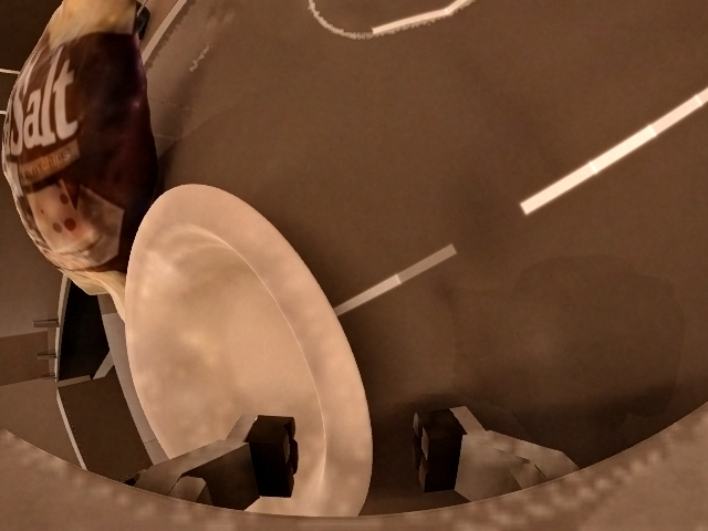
Input: If you measured straight from pixel [60, 92] to pixel [135, 59] with a ruler, what would you get?
Output: It's about 0.047 m.
Input: Distance of pixel [304, 354] from the lens?
Output: Somewhere near 0.075 m.
Input: Please identify which of pixel [509, 482] and pixel [60, 92] is nearest the camera.
Output: I'd say pixel [509, 482].
